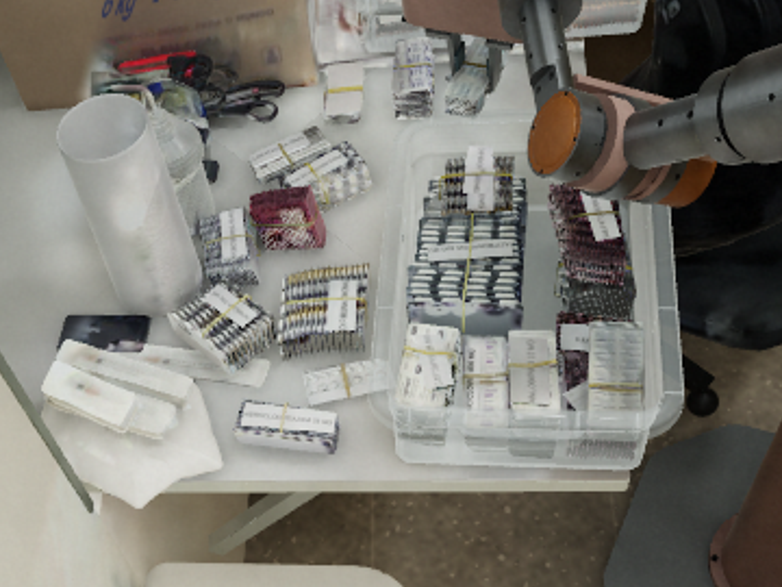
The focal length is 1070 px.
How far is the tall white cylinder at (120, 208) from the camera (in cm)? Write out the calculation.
Physical span ≈ 9.0 cm
Edges: (87, 220), (173, 190)
Span in the image = √((173 - 87)² + (220 - 190)²) = 91 px
Distance = focal length × physical span / span in the image = 1070 × 9.0 / 91 = 105.8 cm
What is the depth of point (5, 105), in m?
1.40
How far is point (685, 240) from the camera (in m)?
1.41
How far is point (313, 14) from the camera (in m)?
1.30
